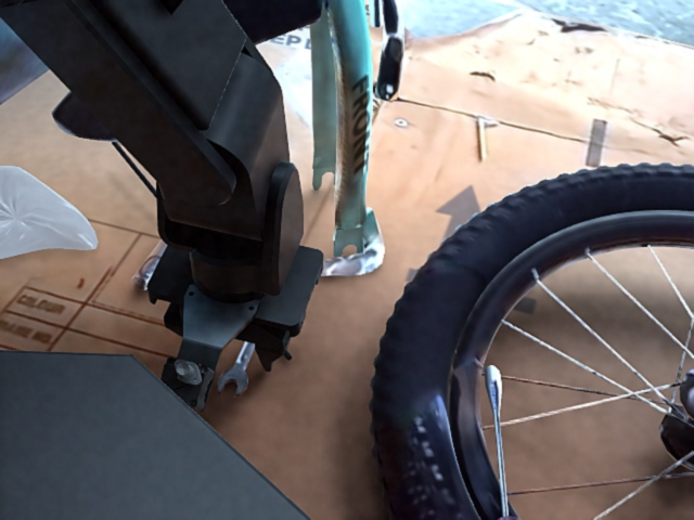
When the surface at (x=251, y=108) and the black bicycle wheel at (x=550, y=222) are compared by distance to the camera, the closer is the surface at (x=251, y=108).
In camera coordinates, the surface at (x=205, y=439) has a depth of three hundred thirty-five millimetres.
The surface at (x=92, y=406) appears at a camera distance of three hundred forty-three millimetres.
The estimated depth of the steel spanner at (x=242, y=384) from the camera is six hundred seventy-nine millimetres.
